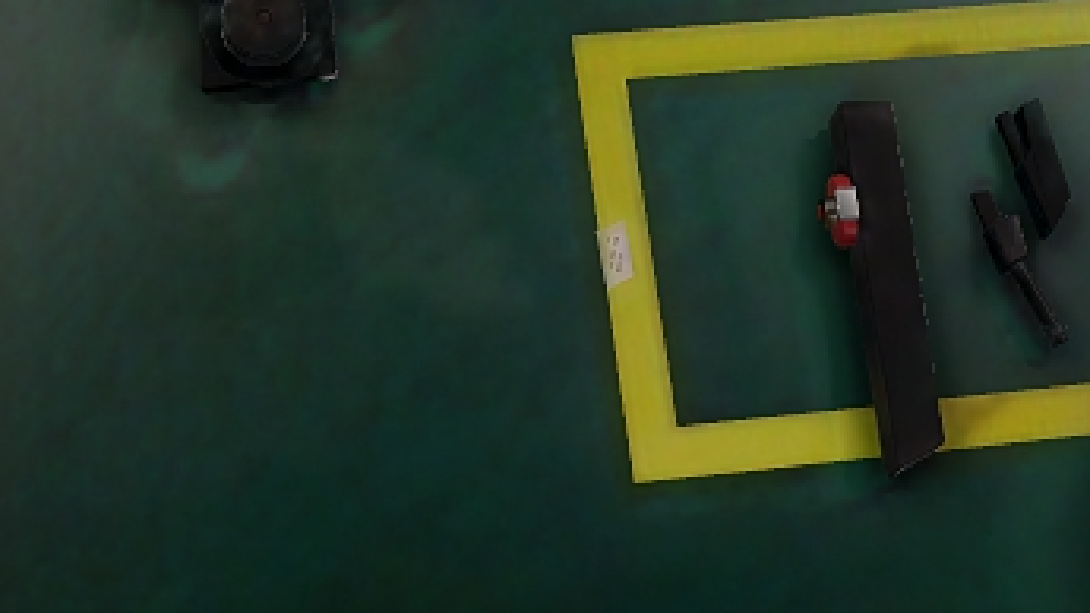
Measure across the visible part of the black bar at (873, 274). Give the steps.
Physical span ≈ 15.4 cm
Opposite edges: (846, 101), (903, 467)
Apparent span = sqrt((903 - 846)^2 + (467 - 101)^2) = 370 px
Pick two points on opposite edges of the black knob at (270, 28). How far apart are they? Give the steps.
Physical span ≈ 5.8 cm
Opposite edges: (199, 34), (334, 23)
Apparent span = sqrt((334 - 199)^2 + (34 - 23)^2) = 135 px
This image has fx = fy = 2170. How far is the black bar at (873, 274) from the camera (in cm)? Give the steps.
Depth = focal length * physical span / apparent span = 2170 * 15.4 / 370 = 90.3 cm
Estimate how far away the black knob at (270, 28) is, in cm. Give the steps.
Depth = focal length * physical span / apparent span = 2170 * 5.8 / 135 = 93.2 cm
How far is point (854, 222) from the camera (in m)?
0.90
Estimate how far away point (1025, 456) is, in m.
0.89
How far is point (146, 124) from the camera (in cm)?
92.3
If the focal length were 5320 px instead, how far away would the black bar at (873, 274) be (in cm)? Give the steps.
Depth = focal length * physical span / apparent span = 5320 * 15.4 / 370 = 221.4 cm
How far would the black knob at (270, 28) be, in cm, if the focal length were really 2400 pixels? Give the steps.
Depth = focal length * physical span / apparent span = 2400 * 5.8 / 135 = 103.1 cm
